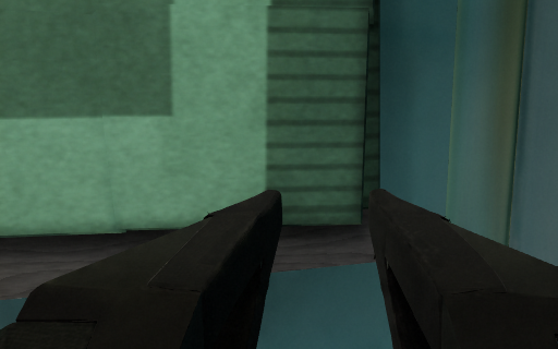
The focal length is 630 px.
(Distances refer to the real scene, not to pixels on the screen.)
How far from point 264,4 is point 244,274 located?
9.7 centimetres

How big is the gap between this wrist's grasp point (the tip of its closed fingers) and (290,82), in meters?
0.048

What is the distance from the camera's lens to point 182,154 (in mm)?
192

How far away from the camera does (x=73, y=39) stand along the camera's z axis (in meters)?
0.182

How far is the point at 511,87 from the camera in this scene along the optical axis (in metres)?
0.316

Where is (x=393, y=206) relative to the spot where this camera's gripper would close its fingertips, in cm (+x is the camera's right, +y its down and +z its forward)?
(1.4, -0.2, -2.4)

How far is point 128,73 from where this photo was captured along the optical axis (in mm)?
186

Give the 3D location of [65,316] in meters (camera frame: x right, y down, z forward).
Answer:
(-0.029, 0.019, 0.085)

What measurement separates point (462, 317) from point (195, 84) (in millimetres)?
126

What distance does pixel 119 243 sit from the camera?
0.671 feet

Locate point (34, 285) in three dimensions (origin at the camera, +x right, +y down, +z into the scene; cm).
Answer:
(-7.9, 3.6, 20.3)

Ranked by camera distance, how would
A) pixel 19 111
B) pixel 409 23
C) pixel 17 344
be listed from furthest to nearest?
pixel 409 23
pixel 19 111
pixel 17 344

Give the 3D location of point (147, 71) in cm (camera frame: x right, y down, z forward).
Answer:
(-3.9, -3.1, 18.6)

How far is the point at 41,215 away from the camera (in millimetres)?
189

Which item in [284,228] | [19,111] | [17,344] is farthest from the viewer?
[284,228]

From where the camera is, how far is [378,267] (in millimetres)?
149

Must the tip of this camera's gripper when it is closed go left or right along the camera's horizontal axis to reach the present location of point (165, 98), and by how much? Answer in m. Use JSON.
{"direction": "left", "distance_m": 0.046}

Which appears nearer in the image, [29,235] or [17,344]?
[17,344]

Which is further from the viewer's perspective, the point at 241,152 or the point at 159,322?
the point at 241,152

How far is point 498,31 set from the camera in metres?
0.309

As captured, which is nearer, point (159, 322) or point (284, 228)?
point (159, 322)

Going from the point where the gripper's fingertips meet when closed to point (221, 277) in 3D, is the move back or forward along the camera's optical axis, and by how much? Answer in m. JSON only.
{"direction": "back", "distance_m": 0.063}

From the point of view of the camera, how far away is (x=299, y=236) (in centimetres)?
21.2

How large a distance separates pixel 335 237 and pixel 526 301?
0.131 metres

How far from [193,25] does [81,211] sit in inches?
2.57

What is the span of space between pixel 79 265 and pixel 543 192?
0.221 m

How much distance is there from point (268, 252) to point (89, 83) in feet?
0.260
